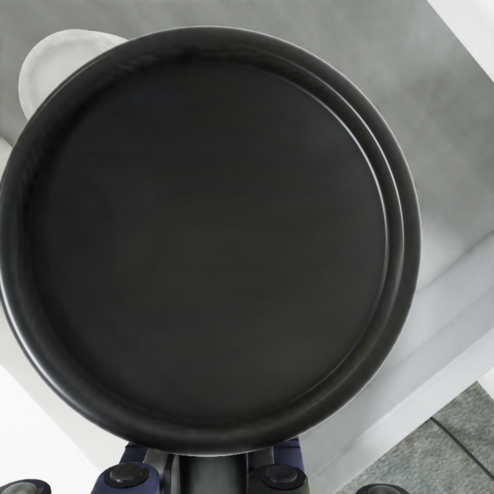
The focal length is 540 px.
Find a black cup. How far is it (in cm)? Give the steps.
Position in the image: (171, 259)
Edges: (54, 88), (358, 393)
Span in the image = sqrt((358 - 54)^2 + (393 - 88)^2) = 431 px
Actual span ≈ 8.5 cm
Depth = focal length * actual span / span in the image = 540 * 8.5 / 431 = 10.6 cm
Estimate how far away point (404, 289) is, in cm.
10.7
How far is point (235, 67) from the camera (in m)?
0.113
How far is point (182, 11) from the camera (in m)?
0.304
